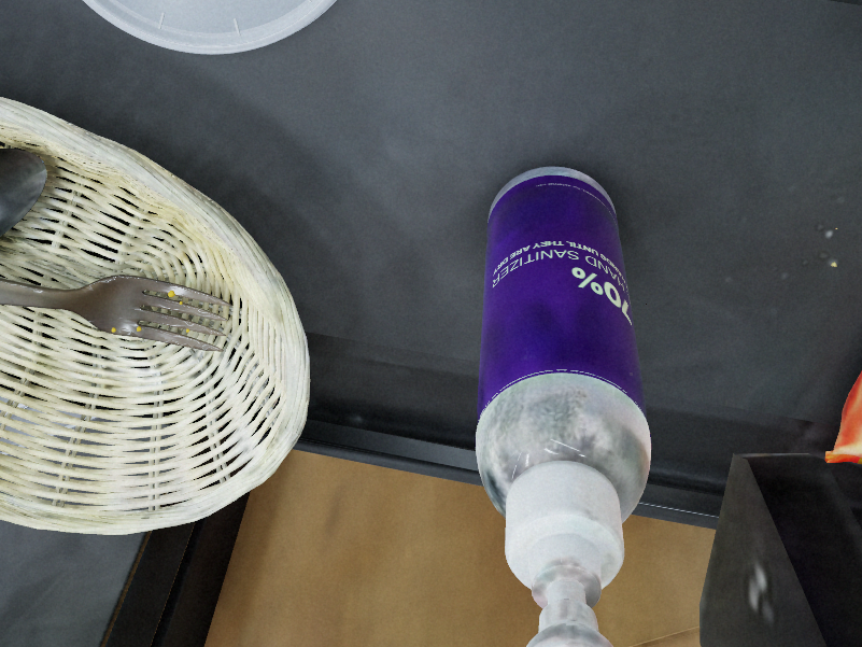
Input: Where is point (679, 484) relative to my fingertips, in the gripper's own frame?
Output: In gripper coordinates, the offset from the fingertips to point (679, 484) is 13.4 centimetres to the right, 26.1 centimetres down and 28.5 centimetres forward.
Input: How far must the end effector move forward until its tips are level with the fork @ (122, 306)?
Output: 30.0 centimetres more.
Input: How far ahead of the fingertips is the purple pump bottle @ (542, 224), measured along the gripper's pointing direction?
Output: 25.3 centimetres more.
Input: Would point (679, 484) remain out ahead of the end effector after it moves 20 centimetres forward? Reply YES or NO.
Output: YES
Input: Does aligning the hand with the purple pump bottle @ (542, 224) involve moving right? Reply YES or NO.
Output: YES
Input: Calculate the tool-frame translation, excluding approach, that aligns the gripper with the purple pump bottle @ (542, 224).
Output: Shift 6.4 centimetres to the right and 12.2 centimetres down.
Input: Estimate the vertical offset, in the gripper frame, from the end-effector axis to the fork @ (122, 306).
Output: The TCP, moving up or down in the gripper's frame to center on the fork @ (122, 306), needs to go 18.5 centimetres down.
